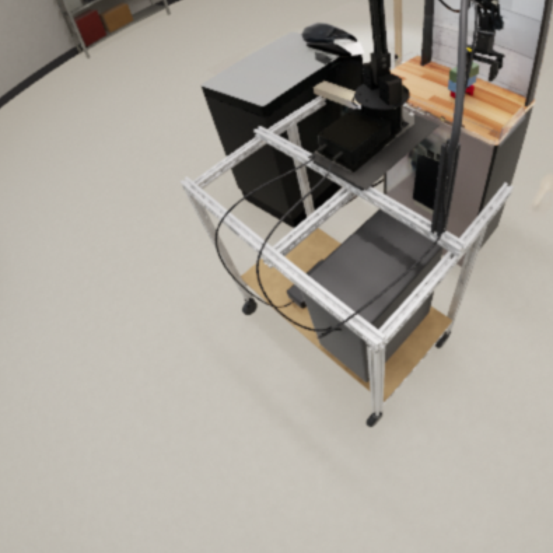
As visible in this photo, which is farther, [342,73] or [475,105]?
[342,73]

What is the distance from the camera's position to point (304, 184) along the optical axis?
1063 millimetres

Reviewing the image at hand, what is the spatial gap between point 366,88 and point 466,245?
374 millimetres

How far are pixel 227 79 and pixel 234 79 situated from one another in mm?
27

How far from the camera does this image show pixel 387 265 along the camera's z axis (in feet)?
2.313

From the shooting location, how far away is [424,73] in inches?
36.51

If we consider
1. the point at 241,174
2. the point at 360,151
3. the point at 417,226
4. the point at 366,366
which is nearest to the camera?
the point at 417,226

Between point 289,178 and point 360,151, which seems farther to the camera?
point 289,178

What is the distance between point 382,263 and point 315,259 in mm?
418

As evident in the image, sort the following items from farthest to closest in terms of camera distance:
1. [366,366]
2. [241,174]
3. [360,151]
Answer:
[241,174] > [366,366] > [360,151]

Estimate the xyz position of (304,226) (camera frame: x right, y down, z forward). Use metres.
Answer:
(0.050, -0.091, 0.700)

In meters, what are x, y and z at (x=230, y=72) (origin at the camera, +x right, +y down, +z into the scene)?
(-0.169, -0.653, 1.141)

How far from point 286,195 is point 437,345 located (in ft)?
2.200

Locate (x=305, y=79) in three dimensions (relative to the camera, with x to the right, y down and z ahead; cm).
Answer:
(7.2, -56.8, 102.5)

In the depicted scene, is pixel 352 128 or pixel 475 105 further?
pixel 475 105

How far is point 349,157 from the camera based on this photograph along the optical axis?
2.219 feet

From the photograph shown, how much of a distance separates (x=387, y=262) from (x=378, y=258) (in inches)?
0.73

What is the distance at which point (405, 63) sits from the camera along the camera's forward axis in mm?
974

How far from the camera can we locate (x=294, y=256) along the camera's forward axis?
1139 mm

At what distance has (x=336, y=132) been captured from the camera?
695 mm

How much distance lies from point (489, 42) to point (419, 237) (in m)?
0.444

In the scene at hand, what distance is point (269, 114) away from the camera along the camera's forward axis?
3.299ft

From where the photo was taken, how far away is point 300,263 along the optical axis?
3.678ft
